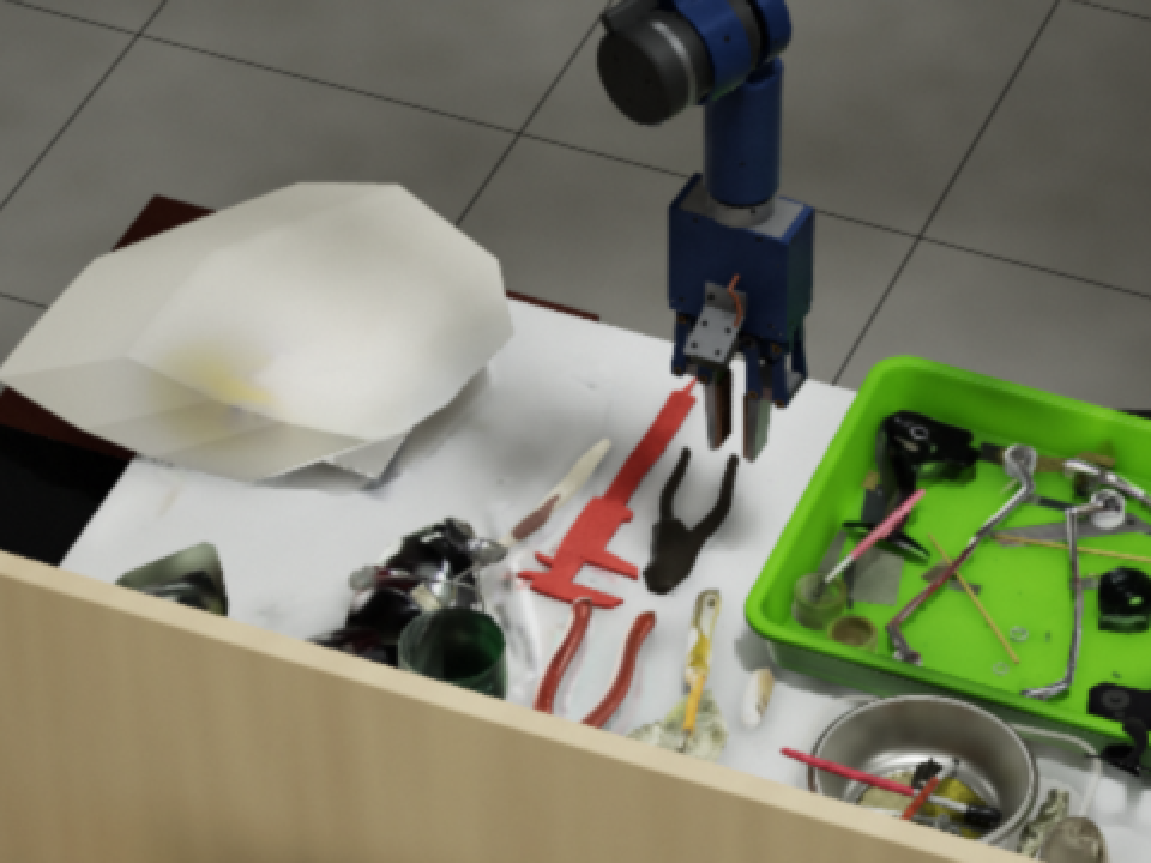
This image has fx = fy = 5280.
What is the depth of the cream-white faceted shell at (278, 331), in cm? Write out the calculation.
Actual size ≈ 31.7 cm
Edges: (50, 410), (496, 258)
Size in the image = √((496 - 50)² + (410 - 258)²) = 471 px
Depth = focal length × actual size / size in the image = 5280 × 31.7 / 471 = 355.4 cm
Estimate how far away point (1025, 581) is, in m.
3.415
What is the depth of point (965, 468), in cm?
346.6
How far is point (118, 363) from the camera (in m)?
3.503
